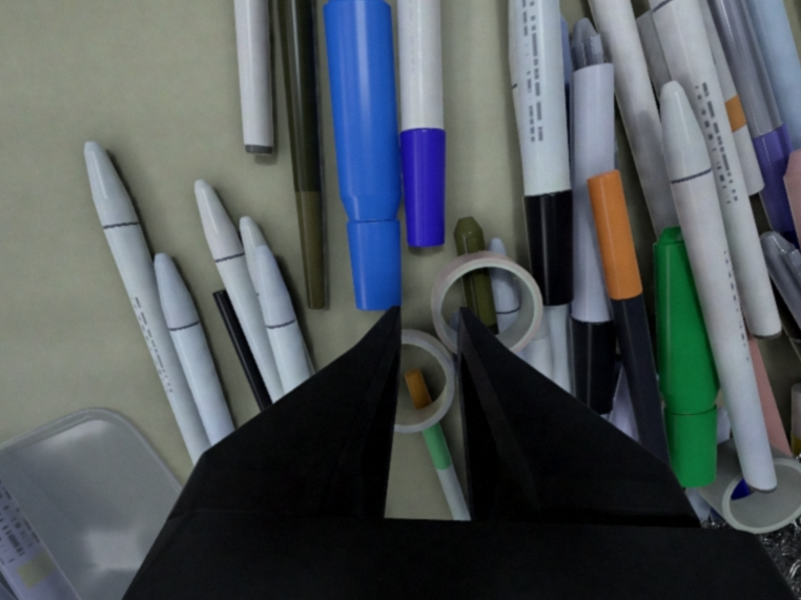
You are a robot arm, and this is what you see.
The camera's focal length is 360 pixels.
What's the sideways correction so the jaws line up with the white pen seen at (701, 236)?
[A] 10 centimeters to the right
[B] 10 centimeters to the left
[A]
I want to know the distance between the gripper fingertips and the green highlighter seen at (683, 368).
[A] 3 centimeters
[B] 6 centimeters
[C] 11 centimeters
[C]
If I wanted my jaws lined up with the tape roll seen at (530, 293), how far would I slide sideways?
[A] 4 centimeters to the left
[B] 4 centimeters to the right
[B]
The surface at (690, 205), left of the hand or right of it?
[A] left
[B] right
[B]
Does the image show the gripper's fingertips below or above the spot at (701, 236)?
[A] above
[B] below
[B]
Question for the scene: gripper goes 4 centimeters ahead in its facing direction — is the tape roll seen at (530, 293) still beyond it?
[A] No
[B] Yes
[A]
